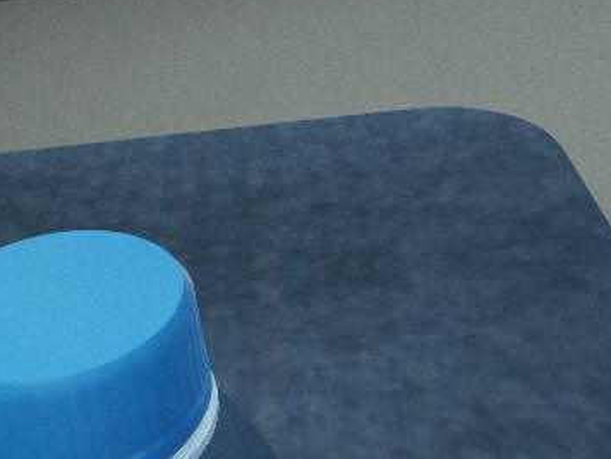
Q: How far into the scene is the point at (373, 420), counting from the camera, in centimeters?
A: Close to 42.6 cm.
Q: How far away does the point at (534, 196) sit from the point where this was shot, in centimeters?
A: Estimated at 56.3 cm.
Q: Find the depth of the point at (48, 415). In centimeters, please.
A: Roughly 12.6 cm from the viewpoint.
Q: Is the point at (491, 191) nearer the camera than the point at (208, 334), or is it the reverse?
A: Going with the point at (208, 334).
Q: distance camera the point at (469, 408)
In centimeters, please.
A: The point at (469, 408) sits about 42.9 cm away.
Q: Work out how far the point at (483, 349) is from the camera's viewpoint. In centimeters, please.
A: It's 45.9 cm away.
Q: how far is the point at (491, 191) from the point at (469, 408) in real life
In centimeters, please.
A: Looks like 16.9 cm.
